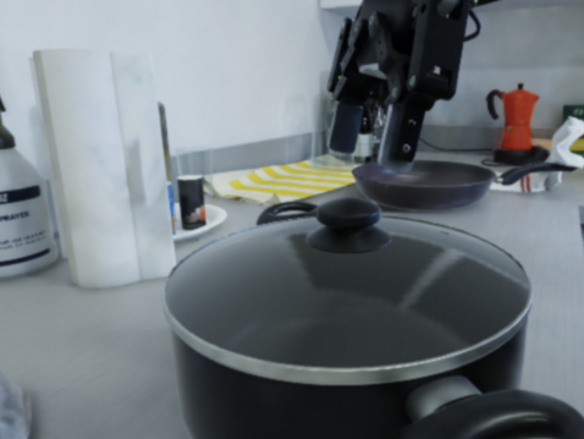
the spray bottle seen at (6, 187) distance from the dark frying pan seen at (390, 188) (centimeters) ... 58
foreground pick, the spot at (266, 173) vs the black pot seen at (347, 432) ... black pot seen at (347, 432)
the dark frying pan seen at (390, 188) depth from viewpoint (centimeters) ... 81
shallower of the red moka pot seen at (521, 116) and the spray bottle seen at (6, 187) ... spray bottle
